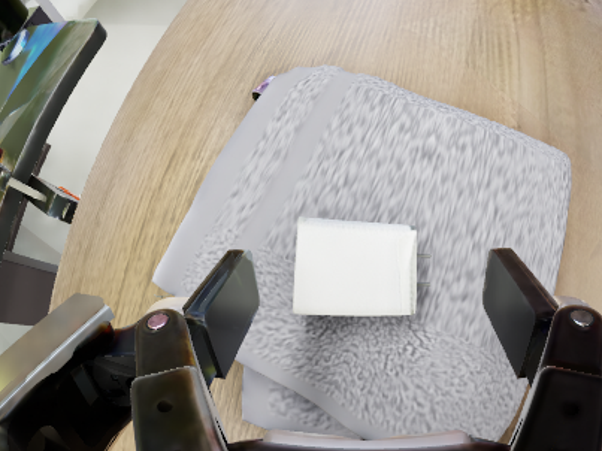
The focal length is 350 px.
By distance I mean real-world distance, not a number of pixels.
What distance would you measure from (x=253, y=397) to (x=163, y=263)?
82mm

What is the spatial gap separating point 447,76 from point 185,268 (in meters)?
0.196

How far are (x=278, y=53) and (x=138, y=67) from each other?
4.237ft

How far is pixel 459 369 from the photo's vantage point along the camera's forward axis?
137 millimetres

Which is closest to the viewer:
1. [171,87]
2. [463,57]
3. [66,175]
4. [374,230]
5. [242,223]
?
[374,230]

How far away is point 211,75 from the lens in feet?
0.754

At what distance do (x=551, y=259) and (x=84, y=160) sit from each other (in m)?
1.409

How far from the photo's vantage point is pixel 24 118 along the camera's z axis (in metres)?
0.259

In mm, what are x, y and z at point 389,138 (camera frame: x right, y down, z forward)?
(44, -45, 170)

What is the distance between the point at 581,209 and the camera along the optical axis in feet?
0.527

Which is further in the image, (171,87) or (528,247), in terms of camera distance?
(171,87)

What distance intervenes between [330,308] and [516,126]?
0.529 ft

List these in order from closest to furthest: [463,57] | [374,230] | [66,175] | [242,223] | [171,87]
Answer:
[374,230], [242,223], [463,57], [171,87], [66,175]

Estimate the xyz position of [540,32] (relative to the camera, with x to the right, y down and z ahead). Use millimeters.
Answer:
(181, -150, 195)

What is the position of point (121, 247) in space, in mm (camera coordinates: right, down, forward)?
(-117, 16, 208)

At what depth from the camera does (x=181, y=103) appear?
22.8 centimetres

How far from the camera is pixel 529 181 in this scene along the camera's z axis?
5.94 inches

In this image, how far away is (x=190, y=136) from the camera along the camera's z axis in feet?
0.718

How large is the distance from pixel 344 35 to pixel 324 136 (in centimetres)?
9.9

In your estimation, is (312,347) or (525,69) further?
(525,69)

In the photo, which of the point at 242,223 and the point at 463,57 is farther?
the point at 463,57

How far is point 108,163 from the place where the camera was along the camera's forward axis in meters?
0.228

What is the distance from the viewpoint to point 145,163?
0.221 meters
